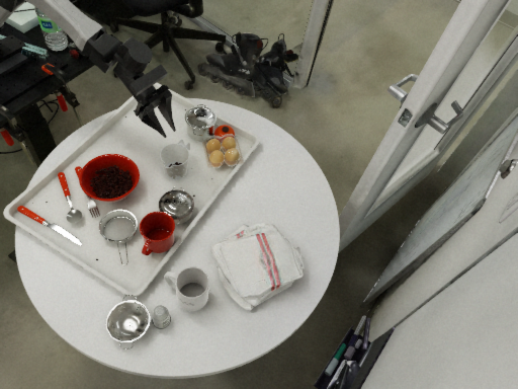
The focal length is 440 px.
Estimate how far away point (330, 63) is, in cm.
285.1
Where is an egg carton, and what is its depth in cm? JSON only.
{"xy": [222, 148], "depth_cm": 132.7}
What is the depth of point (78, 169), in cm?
129.2
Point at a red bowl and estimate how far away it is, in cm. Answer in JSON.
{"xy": [95, 166], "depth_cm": 127.8}
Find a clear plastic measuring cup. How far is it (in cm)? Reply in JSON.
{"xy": [179, 148], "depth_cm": 131.1}
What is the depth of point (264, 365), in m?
1.77
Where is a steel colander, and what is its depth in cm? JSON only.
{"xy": [140, 329], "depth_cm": 106.7}
